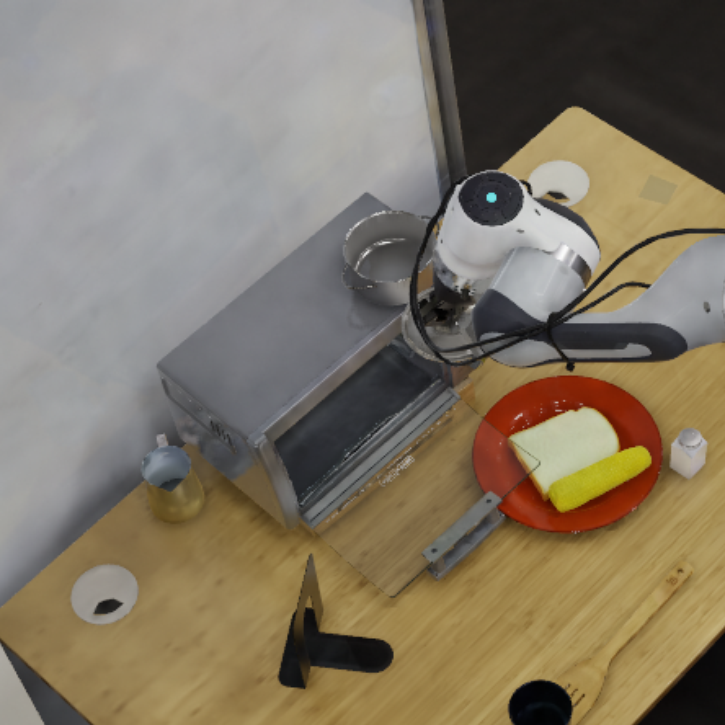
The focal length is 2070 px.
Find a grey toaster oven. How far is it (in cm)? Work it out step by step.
Pixel: (327, 358)
Opposite edges: (253, 282), (473, 551)
Apparent size = sqrt((473 - 253)**2 + (551 - 282)**2) = 348 px
True size ~ 46.0 cm
Distance from the camera = focal length * true size / apparent size = 2070 * 46.0 / 348 = 273.6 cm
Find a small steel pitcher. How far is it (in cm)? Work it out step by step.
Pixel: (178, 500)
Opposite edges: (160, 434), (182, 522)
Apparent size = sqrt((182 - 160)**2 + (522 - 434)**2) = 91 px
True size ~ 12.4 cm
Distance from the camera = focal length * true size / apparent size = 2070 * 12.4 / 91 = 282.1 cm
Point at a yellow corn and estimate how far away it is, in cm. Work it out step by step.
Pixel: (583, 480)
Opposite edges: (550, 501), (649, 455)
Apparent size = sqrt((649 - 550)**2 + (501 - 455)**2) = 109 px
True size ~ 14.7 cm
Distance from the camera = focal length * true size / apparent size = 2070 * 14.7 / 109 = 279.2 cm
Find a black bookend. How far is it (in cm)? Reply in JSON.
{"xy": [350, 650], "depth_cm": 269.3}
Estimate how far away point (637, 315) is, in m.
2.157
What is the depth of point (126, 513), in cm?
285.0
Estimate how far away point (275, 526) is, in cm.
281.3
